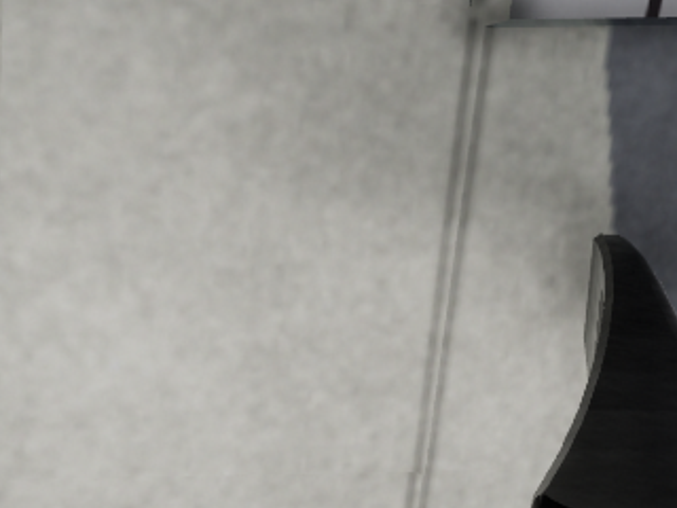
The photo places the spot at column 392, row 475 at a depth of 13.4 centimeters.
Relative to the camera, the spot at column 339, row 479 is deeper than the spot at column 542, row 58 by 2.5 centimeters.
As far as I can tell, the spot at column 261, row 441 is 13.0 centimeters from the camera.
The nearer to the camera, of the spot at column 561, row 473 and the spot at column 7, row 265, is the spot at column 561, row 473.
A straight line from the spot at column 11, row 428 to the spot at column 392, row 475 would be 6.0 centimeters long.
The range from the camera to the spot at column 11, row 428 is 12.7 centimeters.
